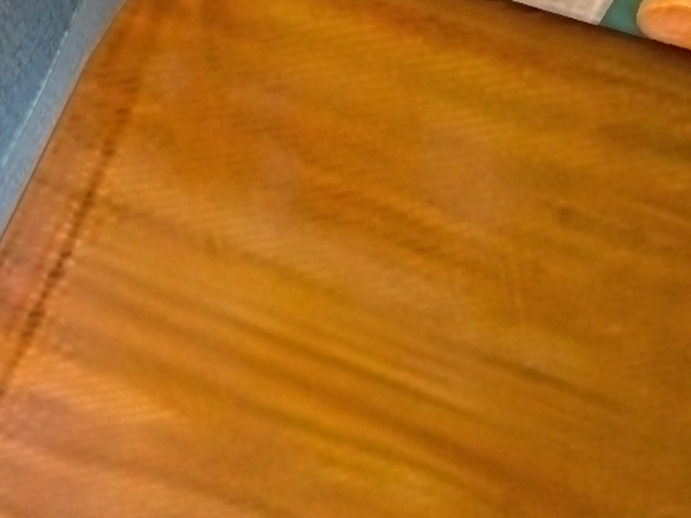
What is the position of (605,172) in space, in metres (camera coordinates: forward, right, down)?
(0.292, 0.085, -0.028)

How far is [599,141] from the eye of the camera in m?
0.296

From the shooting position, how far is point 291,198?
0.938 ft

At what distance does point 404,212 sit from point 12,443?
144 mm

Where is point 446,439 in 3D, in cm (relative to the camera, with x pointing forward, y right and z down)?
(26.3, 3.1, 5.5)

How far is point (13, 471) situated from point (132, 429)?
0.038 m

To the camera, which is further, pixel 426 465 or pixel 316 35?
pixel 316 35

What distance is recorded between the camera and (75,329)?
269 mm

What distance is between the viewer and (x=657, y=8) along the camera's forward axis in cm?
27.6

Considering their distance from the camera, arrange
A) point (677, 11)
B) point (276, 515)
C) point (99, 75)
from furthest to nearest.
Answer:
1. point (99, 75)
2. point (677, 11)
3. point (276, 515)

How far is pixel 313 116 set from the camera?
29.5cm

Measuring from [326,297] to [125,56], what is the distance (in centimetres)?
11.1

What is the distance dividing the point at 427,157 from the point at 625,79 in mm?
73

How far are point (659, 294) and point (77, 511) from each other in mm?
193

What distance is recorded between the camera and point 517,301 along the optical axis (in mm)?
277

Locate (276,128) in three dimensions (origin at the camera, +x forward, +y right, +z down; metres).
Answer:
(0.294, -0.023, -0.044)

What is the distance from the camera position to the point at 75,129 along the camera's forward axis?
291mm

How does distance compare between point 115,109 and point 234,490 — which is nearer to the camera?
point 234,490

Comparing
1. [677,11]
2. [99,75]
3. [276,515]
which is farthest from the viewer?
[99,75]

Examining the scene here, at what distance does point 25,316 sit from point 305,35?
0.442 ft

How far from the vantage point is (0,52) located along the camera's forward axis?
1.531 ft

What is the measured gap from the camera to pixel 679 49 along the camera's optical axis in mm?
307

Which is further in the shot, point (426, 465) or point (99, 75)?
point (99, 75)
